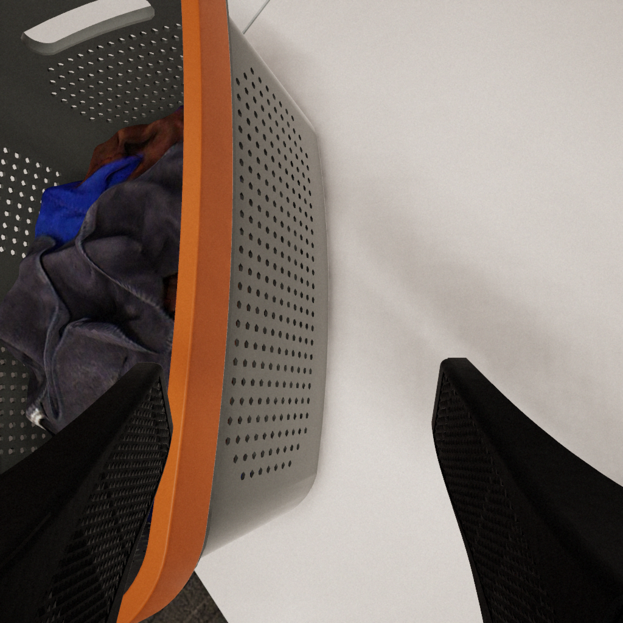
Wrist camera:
What is the distance between the camera and the blue towel near (75, 200)? Tell me briefly. Around 41.0 centimetres.
What is the distance between the camera and point (456, 544)? Tell me briefly. Around 34.5 centimetres.
What is the distance between the camera and point (135, 17)? Tell me briefly. Around 35.9 centimetres.
What is the distance between the camera and point (213, 90)? Tell me briefly. Around 25.0 centimetres.
What is the distance between the camera and point (65, 265)? Tell me briefly. Around 37.8 centimetres.
What is the distance between the camera and point (227, 606)? Tell me briefly. Around 40.5 centimetres.
